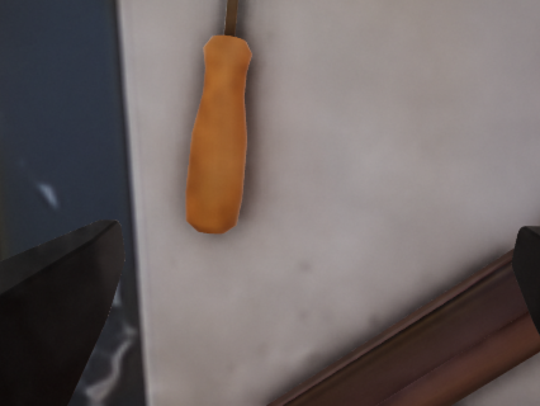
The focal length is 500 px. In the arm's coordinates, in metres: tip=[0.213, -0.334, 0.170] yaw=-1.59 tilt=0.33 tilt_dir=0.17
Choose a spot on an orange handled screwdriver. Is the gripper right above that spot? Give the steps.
Orange handled screwdriver: at (226, 113)
Spot straight below the gripper: (321, 188)
Error right in the image ~ -0.048 m
Error up in the image ~ 0.038 m
Image right, in the arm's axes = (cos(yaw), sin(yaw)) = (cos(-1.59), sin(-1.59)) = (-0.019, -1.000)
Image up, in the arm's axes = (-sin(yaw), cos(yaw)) = (1.000, -0.019)
Move = error right * image right + error up * image up = -0.048 * (-0.019, -1.000) + 0.038 * (1.000, -0.019) = (0.039, 0.047) m
Target = tip + move = (0.213, -0.334) + (0.039, 0.047) = (0.252, -0.287) m
Distance to move = sqrt(0.039**2 + 0.047**2) = 0.061 m
Lined up (within 0.02 m)? 0.061 >= 0.02, so no
